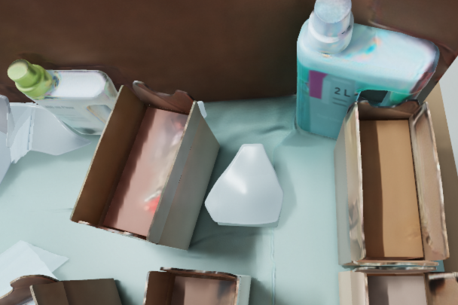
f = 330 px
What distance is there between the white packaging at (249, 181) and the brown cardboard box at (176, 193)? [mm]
132 mm
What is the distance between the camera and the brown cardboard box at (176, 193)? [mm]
496 mm
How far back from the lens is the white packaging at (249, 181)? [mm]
574 mm
